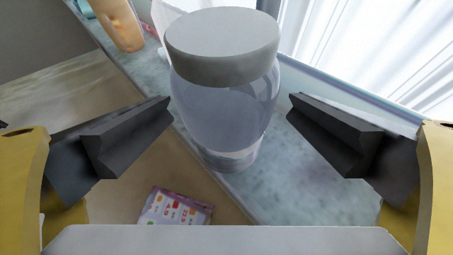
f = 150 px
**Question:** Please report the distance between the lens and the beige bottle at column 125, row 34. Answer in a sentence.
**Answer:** Looking through the camera, the beige bottle at column 125, row 34 is about 27.7 centimetres away.

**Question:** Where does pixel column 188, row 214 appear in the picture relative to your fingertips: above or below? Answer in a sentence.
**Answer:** Pixel column 188, row 214 appears below the fingertips in the picture.

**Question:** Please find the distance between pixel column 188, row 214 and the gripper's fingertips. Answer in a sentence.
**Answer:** Pixel column 188, row 214 sits 24.9 centimetres from the gripper's fingertips.

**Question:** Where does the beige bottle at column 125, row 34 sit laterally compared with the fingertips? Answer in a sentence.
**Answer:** The left/right gap between the gripper fingers and the beige bottle at column 125, row 34 measures 19.5 centimetres left.

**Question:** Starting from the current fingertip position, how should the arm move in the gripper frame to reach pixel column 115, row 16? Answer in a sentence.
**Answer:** Seen from the gripper's frame, the fingertips reach pixel column 115, row 16 by moving 19.7 centimetres left, 10.4 centimetres up and 17.3 centimetres forward.

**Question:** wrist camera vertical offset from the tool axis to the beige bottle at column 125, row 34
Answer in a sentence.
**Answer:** Looking through the wrist camera, the vertical separation between the gripper's forward line and the beige bottle at column 125, row 34 is 8.0 centimetres up.

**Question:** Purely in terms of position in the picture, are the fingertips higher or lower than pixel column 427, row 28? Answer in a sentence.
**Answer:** The fingertips are lower in the picture.

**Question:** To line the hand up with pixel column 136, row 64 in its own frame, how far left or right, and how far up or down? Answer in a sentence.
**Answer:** In the gripper's frame, pointing the fingers straight at pixel column 136, row 64 calls for a shift of 18.0 centimetres left and 2.9 centimetres up.

